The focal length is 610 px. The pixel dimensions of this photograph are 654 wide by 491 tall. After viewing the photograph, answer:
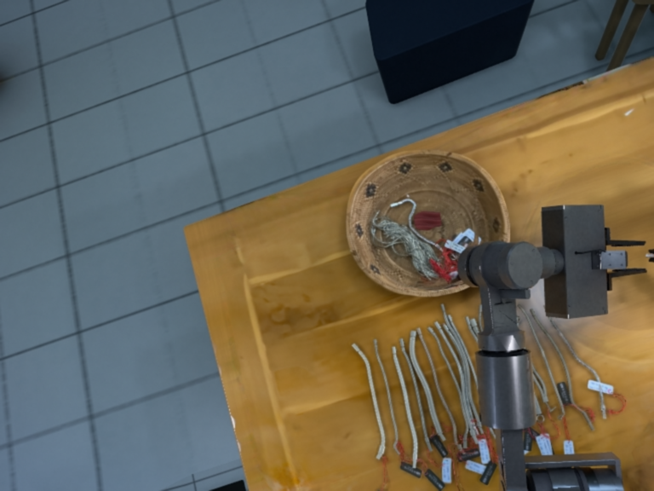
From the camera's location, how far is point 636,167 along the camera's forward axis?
111.5cm

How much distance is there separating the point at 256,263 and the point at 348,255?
7.11 inches

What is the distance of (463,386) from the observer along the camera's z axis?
40.63 inches

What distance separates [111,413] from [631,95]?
66.67 inches

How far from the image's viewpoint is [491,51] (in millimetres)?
2019

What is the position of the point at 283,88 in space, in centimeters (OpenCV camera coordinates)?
(-15.8, -57.8, 222.8)

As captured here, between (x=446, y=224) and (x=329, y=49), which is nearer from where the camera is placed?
(x=446, y=224)

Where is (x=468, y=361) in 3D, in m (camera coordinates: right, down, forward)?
(0.245, 0.201, 1.046)

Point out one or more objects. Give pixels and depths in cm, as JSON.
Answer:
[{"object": "dark pinkish-red cloth", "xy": [423, 217], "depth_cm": 114.2}, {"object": "woven brown basket", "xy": [422, 176], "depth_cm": 116.6}, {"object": "silver-grey bracelet", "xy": [465, 359], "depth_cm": 104.7}]

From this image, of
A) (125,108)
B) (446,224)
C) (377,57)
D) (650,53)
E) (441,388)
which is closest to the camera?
(441,388)

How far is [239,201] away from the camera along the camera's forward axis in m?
2.101

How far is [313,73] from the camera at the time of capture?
87.69 inches

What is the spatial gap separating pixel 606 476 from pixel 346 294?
519mm

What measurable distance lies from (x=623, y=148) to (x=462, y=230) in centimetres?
33.9

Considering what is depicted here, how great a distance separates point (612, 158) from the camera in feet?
3.701

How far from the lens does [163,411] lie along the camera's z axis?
189.7 cm

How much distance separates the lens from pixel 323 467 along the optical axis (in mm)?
1031

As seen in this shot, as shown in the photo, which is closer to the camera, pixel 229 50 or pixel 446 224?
pixel 446 224
